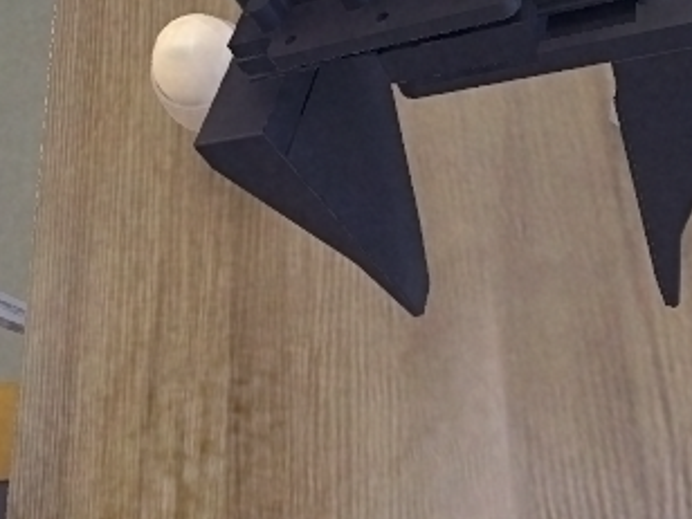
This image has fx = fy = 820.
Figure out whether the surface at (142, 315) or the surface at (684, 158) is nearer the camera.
The surface at (684, 158)

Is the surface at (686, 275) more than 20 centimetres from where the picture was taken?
Yes

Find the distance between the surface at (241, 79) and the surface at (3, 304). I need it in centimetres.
Approx. 54.1 centimetres

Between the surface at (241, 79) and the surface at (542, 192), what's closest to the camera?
The surface at (241, 79)

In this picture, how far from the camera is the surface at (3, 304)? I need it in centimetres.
Approx. 66.5 centimetres

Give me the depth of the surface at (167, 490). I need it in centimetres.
Approx. 36.5 centimetres

